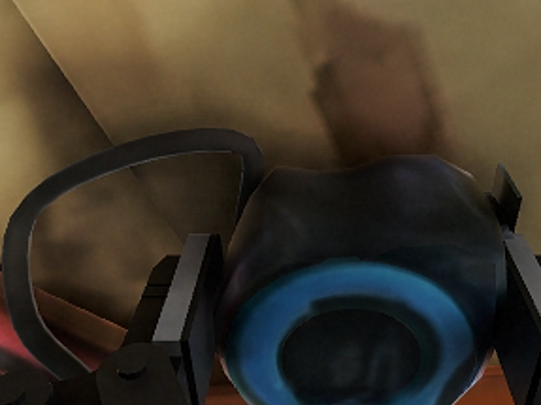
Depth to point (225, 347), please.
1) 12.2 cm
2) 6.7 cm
1) 12.2 cm
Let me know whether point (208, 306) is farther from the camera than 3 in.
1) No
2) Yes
2) Yes
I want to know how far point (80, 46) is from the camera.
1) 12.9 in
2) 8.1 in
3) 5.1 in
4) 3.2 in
3) 5.1 in
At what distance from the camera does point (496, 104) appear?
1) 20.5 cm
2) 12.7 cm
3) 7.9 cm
2) 12.7 cm
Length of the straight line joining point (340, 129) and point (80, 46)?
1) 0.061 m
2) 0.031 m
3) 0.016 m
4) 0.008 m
1) 0.061 m
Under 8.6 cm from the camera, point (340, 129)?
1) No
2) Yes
1) No
